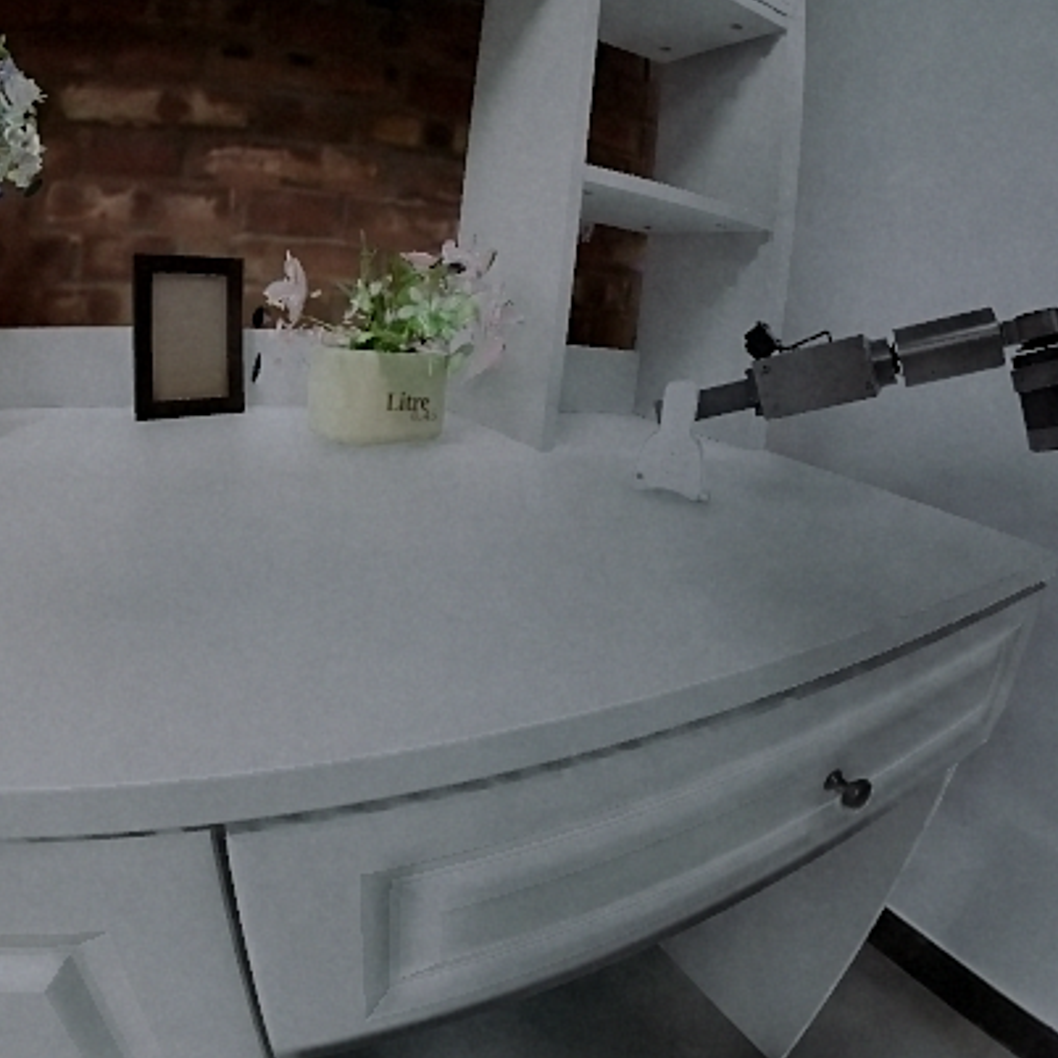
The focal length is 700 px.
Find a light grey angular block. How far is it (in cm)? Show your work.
Pixel: (675, 451)
Edges: (671, 382), (671, 488)
Size in the image = 488 - 382 = 106 px
Physical size ≈ 7.8 cm
Distance from the camera = focal length * physical size / size in the image = 700 * 7.8 / 106 = 51.5 cm
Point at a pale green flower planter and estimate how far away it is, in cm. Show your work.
Pixel: (361, 393)
Edges: (307, 393), (447, 398)
Size in the image = sqrt((447 - 307)^2 + (398 - 393)^2) = 140 px
Physical size ≈ 11.9 cm
Distance from the camera = focal length * physical size / size in the image = 700 * 11.9 / 140 = 59.5 cm
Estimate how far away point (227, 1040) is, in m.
0.200
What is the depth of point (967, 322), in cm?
42.9
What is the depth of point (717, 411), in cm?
54.4
